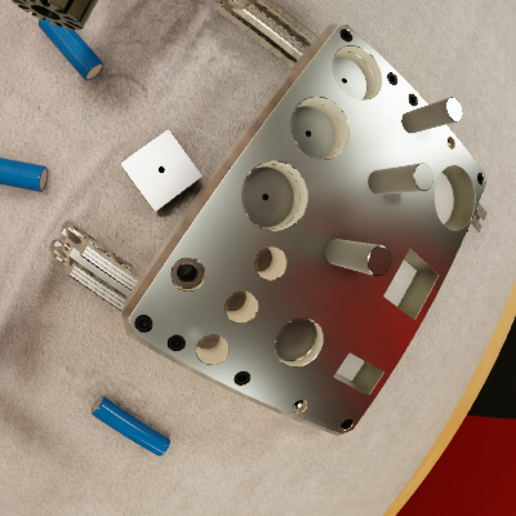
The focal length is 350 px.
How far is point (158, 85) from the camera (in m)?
0.241
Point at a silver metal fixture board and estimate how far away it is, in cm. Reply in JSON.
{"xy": [292, 319], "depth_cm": 20.4}
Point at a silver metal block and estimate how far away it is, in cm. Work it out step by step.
Location: (156, 160)
Edges: (143, 145), (179, 194)
Apparent size = sqrt((179 - 143)^2 + (194 - 145)^2) = 61 px
Physical size: about 3.8 cm
Distance = focal length * physical size / apparent size = 350 * 3.8 / 61 = 21.8 cm
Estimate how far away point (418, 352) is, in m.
0.316
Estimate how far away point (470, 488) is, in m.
0.481
